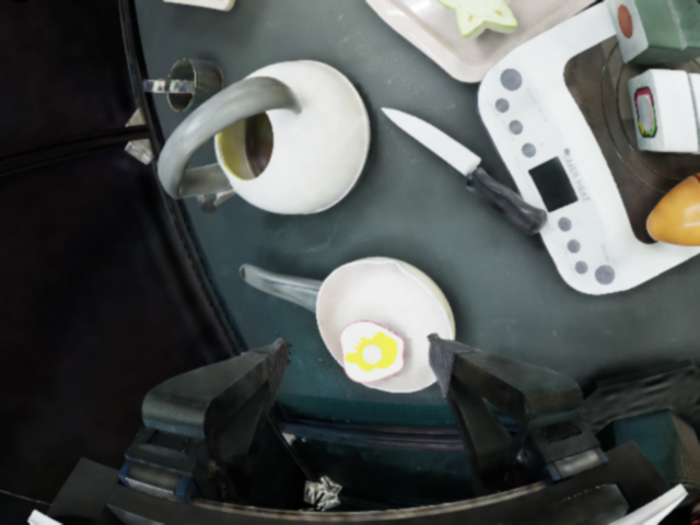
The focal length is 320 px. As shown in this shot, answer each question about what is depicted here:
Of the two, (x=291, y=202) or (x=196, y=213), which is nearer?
(x=291, y=202)

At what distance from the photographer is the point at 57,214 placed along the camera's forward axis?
0.767 ft

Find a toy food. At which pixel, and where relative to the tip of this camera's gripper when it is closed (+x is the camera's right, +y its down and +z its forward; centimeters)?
[373, 352], offset (1.5, 3.4, 10.7)

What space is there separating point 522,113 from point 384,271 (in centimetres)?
15.4

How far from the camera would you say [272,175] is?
19.0 cm

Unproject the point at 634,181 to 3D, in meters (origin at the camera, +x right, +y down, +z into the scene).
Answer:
(0.155, -0.044, 0.120)

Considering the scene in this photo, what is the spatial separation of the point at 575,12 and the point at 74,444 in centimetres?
53.4

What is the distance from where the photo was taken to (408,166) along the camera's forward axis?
8.52 inches

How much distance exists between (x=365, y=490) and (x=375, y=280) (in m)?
0.365

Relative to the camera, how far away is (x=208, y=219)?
1.118 ft

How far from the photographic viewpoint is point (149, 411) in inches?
2.55

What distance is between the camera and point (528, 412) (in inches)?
2.62

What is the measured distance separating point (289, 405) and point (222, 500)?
0.354m

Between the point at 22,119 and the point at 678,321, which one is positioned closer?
the point at 678,321

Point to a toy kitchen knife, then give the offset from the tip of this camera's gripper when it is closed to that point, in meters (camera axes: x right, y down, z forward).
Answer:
(528,219), offset (0.098, -0.064, 0.015)

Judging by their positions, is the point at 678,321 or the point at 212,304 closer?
the point at 678,321

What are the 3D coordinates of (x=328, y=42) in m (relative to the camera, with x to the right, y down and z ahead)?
(-0.017, -0.172, 0.206)

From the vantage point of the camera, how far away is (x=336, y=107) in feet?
0.603

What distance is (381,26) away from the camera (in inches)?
7.28

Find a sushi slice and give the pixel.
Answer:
[631, 39]
